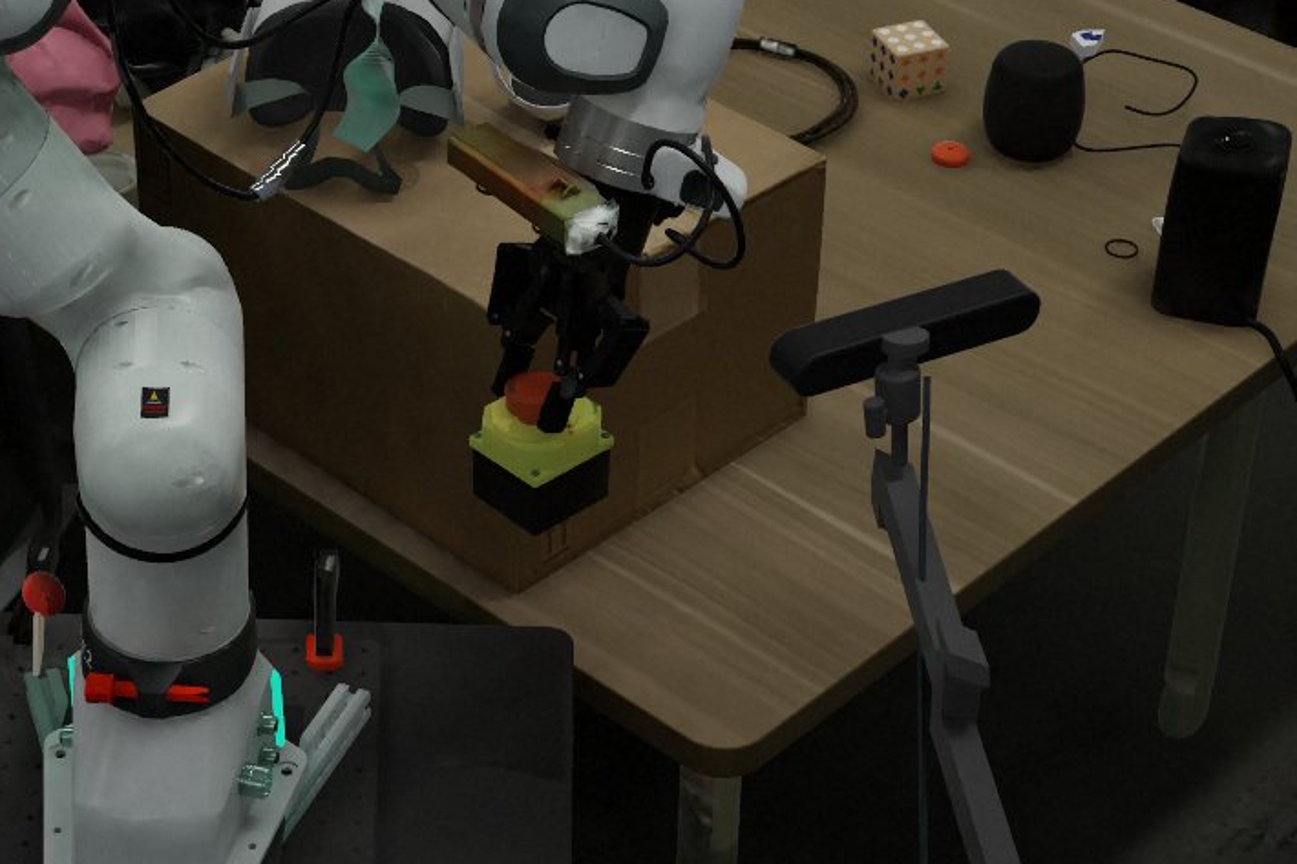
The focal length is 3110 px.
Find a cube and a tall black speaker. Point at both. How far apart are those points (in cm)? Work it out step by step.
Cube: at (899, 48), depth ≈ 307.8 cm
Tall black speaker: at (1204, 240), depth ≈ 273.0 cm
Offset across the image ≈ 28.6 cm
Depth offset = 307.8 − 273.0 = 34.8 cm
Total distance = √(offset across the image² + depth offset²) = √(28.6² + 34.8²) = 45.0 cm
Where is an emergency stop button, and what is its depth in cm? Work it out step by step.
Location: (521, 492)
Edge pixels: (484, 412), (604, 498)
Apparent size = √((604 − 484)² + (498 − 412)²) = 148 px
Actual size ≈ 10.6 cm
Depth = focal length × actual size ÷ apparent size = 3110 × 10.6 ÷ 148 = 222.7 cm
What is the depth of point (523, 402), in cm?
211.1
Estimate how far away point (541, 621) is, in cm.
244.6
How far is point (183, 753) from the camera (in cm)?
207.5
